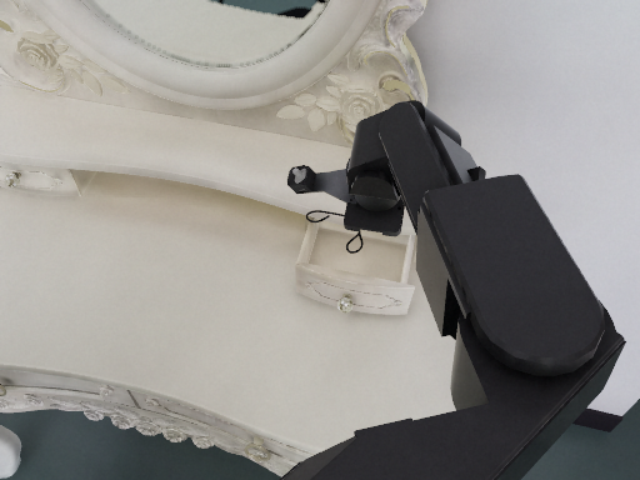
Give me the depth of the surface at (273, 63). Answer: Approx. 891 mm.
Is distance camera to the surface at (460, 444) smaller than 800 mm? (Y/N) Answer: Y.
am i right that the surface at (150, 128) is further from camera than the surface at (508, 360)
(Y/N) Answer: Y.
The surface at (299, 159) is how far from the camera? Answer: Approx. 963 mm.
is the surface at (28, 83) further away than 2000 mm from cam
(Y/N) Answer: N.
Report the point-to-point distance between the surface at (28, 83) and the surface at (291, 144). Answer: Approx. 443 mm.
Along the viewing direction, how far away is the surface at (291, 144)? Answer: Approx. 984 mm.
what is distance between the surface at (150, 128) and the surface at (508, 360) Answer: Approx. 762 mm.
